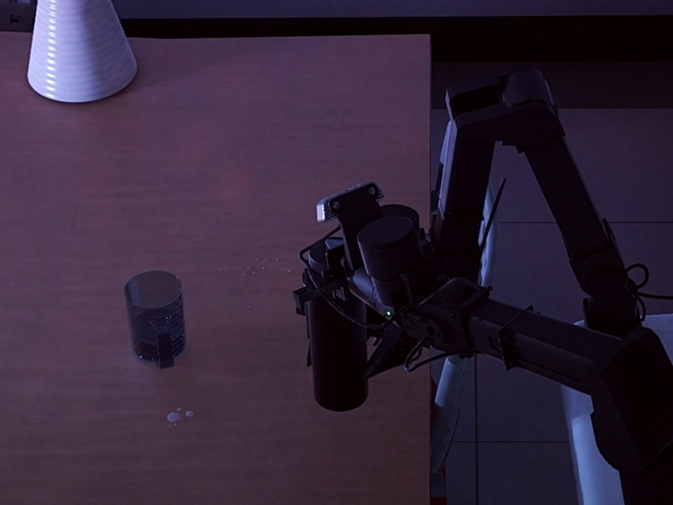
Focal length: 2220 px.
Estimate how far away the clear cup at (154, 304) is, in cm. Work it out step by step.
True size ≈ 12.9 cm
Edges: (150, 270), (163, 368)
Apparent size = √((163 − 150)² + (368 − 270)²) = 99 px
Depth = focal length × true size ÷ apparent size = 2220 × 12.9 ÷ 99 = 289.3 cm
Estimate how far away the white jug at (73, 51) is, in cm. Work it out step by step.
True size ≈ 15.0 cm
Edges: (31, 51), (132, 51)
Apparent size = 132 − 31 = 101 px
Depth = focal length × true size ÷ apparent size = 2220 × 15.0 ÷ 101 = 329.7 cm
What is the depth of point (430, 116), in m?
3.218
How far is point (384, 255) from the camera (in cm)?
228.9
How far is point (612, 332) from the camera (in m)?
2.785
